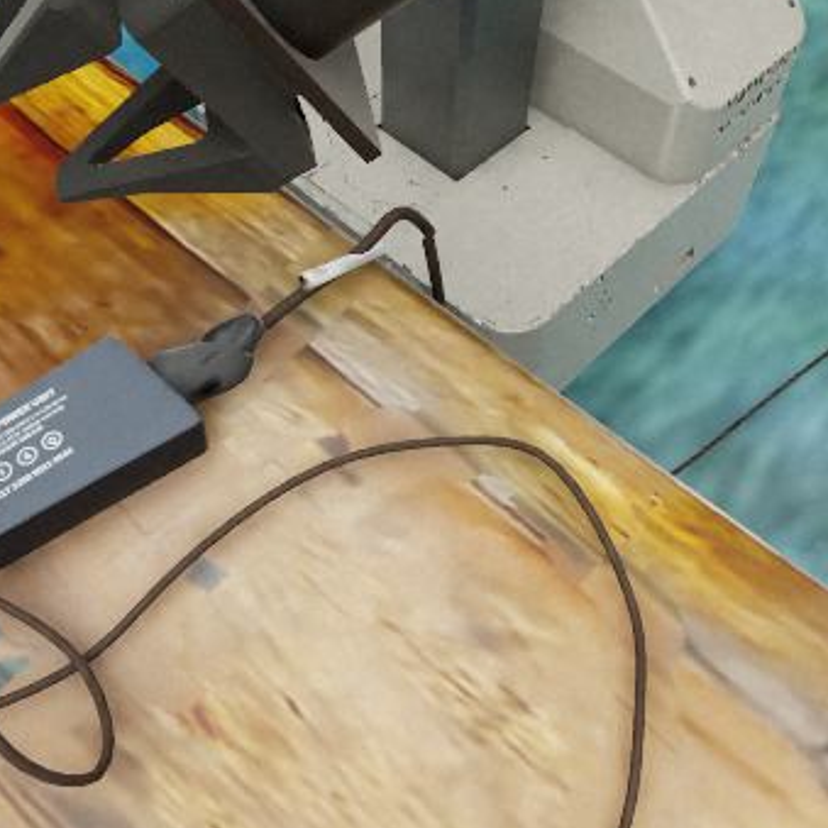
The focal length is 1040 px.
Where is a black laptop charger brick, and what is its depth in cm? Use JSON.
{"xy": [108, 411], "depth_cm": 38.7}
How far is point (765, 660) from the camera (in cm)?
36.9
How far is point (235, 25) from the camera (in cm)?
26.1
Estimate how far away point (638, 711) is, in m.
0.35
